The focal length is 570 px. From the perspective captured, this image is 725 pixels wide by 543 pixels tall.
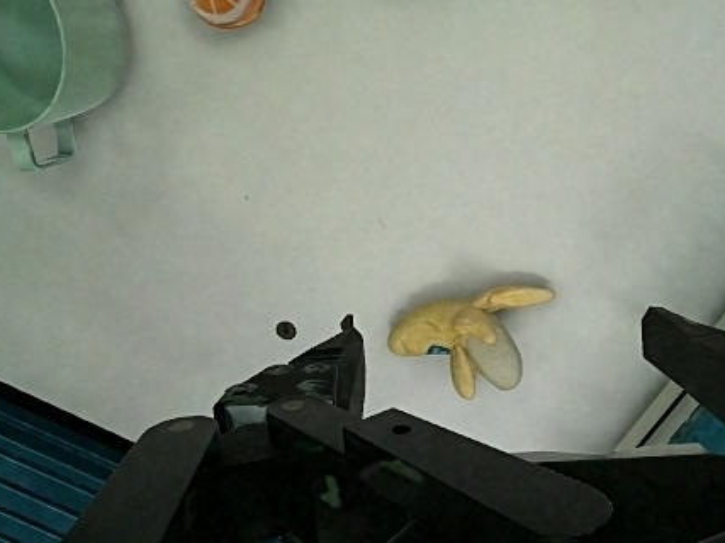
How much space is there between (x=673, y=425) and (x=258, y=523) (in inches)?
16.60

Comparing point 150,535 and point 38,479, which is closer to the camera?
point 150,535

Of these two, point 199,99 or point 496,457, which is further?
point 199,99

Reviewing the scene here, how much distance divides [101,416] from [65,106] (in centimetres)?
34.0

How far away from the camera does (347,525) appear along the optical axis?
0.088 metres

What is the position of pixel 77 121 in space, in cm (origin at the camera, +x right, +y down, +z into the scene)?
(-23.7, -12.5, 48.4)

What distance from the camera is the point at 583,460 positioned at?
0.082m

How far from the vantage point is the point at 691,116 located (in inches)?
15.48

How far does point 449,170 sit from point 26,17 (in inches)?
13.80

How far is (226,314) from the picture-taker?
52.8 cm

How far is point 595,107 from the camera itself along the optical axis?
0.403 m

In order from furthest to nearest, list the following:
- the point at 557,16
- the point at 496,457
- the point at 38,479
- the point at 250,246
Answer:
the point at 38,479, the point at 250,246, the point at 557,16, the point at 496,457

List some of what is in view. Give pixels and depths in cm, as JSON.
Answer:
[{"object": "plush banana", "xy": [489, 347], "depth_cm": 42.6}]

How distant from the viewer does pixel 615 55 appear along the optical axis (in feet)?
1.274

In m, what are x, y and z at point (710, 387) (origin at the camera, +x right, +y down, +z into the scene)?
(0.086, 0.029, 0.136)

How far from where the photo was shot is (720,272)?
16.90 inches

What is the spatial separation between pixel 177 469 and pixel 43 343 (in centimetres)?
57.5

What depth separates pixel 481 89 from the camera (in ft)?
1.357
